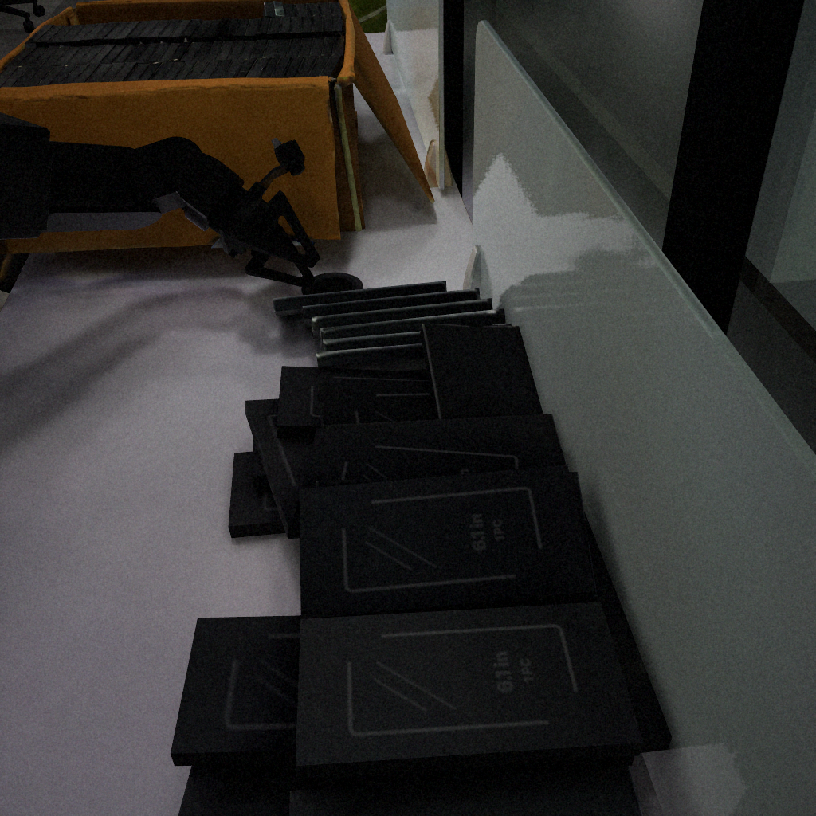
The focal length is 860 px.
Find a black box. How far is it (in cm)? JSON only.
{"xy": [465, 667], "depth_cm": 49.1}
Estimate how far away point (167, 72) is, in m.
1.073
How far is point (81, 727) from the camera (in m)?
0.576
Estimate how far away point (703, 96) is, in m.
0.468
